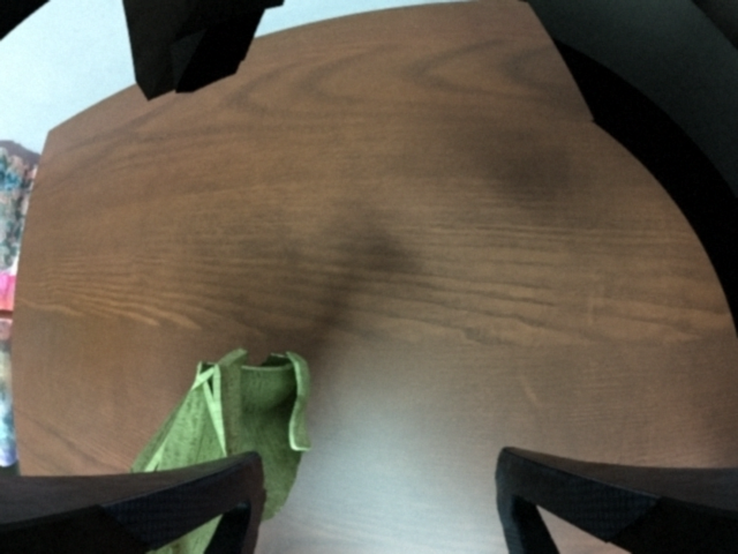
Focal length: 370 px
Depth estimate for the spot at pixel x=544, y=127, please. Approximately 10.9 inches.
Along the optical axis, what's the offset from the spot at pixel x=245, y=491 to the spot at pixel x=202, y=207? The spot at pixel x=202, y=207 is farther by 11.1 inches.
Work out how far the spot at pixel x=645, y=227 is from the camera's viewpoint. About 9.6 inches from the camera.
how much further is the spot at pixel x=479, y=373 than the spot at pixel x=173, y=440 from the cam It's 5.5 inches farther away.
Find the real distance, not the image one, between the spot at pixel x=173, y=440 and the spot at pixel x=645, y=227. roughly 13.4 inches
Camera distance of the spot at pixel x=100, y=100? Roughly 18.2 inches from the viewpoint.
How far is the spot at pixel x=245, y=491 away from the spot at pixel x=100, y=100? About 26.1 inches apart.
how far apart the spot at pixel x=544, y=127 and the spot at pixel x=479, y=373 That's roughly 8.3 inches.
